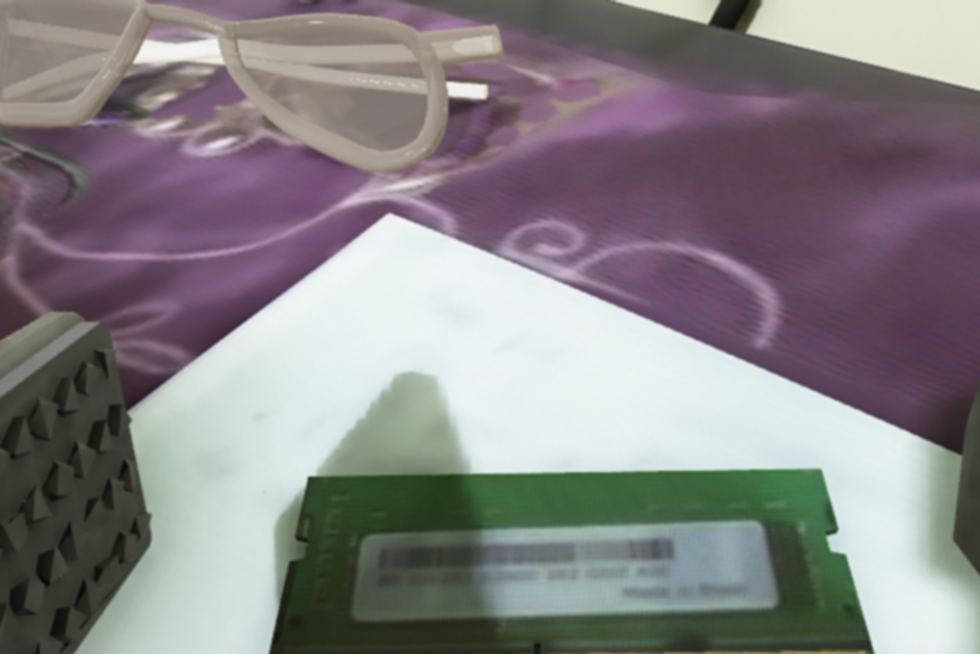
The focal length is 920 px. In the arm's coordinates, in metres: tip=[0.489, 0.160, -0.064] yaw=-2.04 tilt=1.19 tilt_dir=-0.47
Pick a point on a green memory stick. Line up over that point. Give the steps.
Green memory stick: at (442, 584)
Where the gripper would land: (549, 589)
Offset right in the image ≈ -0.013 m
Offset up in the image ≈ 0.000 m
Image right, in the arm's axes = (cos(yaw), sin(yaw)) = (cos(-2.04), sin(-2.04)) = (-0.452, -0.892)
Image up, in the arm's axes = (-sin(yaw), cos(yaw)) = (0.892, -0.452)
Move = offset right × image right + offset up × image up = -0.013 × (-0.452, -0.892) + 0.000 × (0.892, -0.452) = (0.006, 0.012) m
Target = tip + move = (0.489, 0.160) + (0.006, 0.012) = (0.495, 0.172) m
Length of the move = √(0.006² + 0.012²) = 0.013 m
Lined up to begin with (within 0.02 m)? 0.013 < 0.02, so yes
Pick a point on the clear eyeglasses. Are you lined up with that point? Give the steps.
Clear eyeglasses: at (319, 98)
Where the gripper would land: (549, 589)
Offset right in the image ≈ -0.047 m
Offset up in the image ≈ 0.120 m
Image right, in the arm's axes = (cos(yaw), sin(yaw)) = (cos(-2.04), sin(-2.04)) = (-0.452, -0.892)
Image up, in the arm's axes = (-sin(yaw), cos(yaw)) = (0.892, -0.452)
Move = offset right × image right + offset up × image up = -0.047 × (-0.452, -0.892) + 0.120 × (0.892, -0.452) = (0.128, -0.012) m
Target = tip + move = (0.489, 0.160) + (0.128, -0.012) = (0.617, 0.148) m
Length of the move = √(0.128² + (-0.012)²) = 0.129 m
Lined up (within 0.02 m)? 0.129 ≥ 0.02, so no
